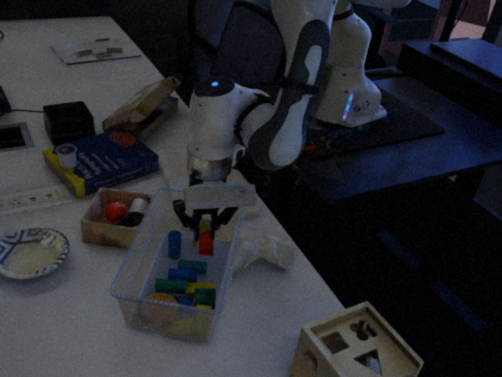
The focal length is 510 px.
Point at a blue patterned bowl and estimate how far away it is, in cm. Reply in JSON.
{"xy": [10, 251], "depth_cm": 106.9}
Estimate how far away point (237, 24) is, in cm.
185.5
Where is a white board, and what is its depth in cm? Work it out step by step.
Pixel: (70, 57)
Opposite edges: (57, 55), (133, 48)
Apparent size = √((133 - 57)² + (55 - 48)²) = 76 px
Real size ≈ 29.6 cm
Distance from the camera = focal length · real size / apparent size = 510 · 29.6 / 76 = 198.6 cm
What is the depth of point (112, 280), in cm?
105.2
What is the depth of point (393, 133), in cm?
135.9
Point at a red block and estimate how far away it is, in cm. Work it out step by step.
Pixel: (208, 245)
Opposite edges: (205, 232), (205, 255)
Apparent size = 255 - 232 = 23 px
Real size ≈ 4.9 cm
Distance from the camera = focal length · real size / apparent size = 510 · 4.9 / 23 = 108.7 cm
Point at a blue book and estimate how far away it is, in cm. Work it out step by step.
Pixel: (116, 156)
Opposite edges: (56, 176), (146, 145)
Apparent size = √((146 - 56)² + (176 - 145)²) = 95 px
Real size ≈ 24.7 cm
Distance from the camera = focal length · real size / apparent size = 510 · 24.7 / 95 = 132.6 cm
